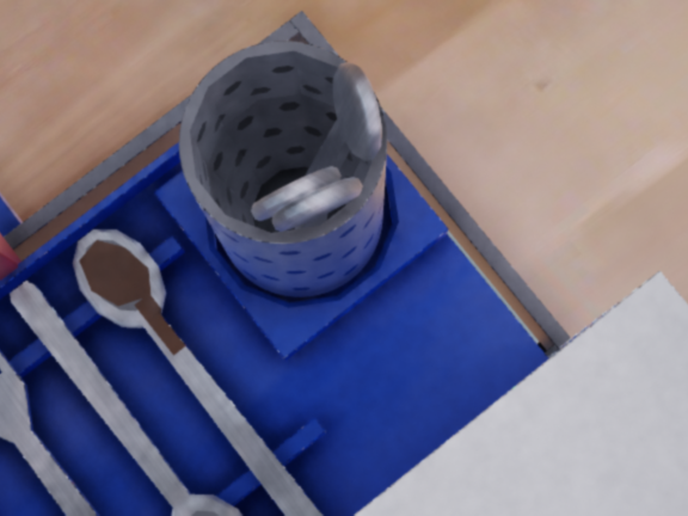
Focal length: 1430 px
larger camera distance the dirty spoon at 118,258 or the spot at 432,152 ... spot at 432,152
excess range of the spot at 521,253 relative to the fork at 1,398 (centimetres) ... 8
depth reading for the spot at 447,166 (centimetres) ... 57
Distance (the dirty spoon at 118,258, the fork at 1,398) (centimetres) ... 6
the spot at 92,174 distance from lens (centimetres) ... 52
